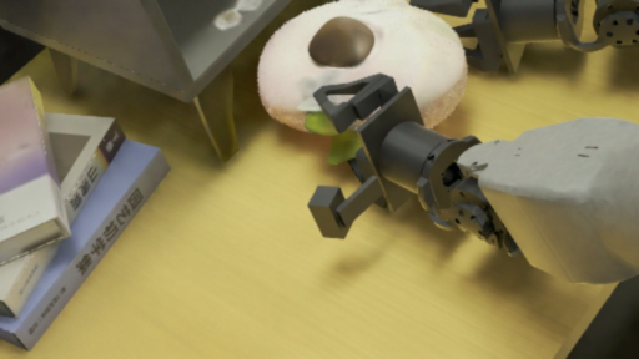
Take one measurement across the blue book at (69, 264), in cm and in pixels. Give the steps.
True size ~ 24.8 cm
Edge pixels: (13, 344), (153, 146)
Apparent size = sqrt((153 - 13)**2 + (344 - 146)**2) = 242 px
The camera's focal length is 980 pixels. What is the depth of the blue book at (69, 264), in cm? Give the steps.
Distance = focal length * true size / apparent size = 980 * 24.8 / 242 = 100.4 cm
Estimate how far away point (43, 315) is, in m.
0.944
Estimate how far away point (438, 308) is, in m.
0.858
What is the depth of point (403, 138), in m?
0.862
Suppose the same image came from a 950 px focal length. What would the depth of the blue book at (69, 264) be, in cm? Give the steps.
Distance = focal length * true size / apparent size = 950 * 24.8 / 242 = 97.4 cm
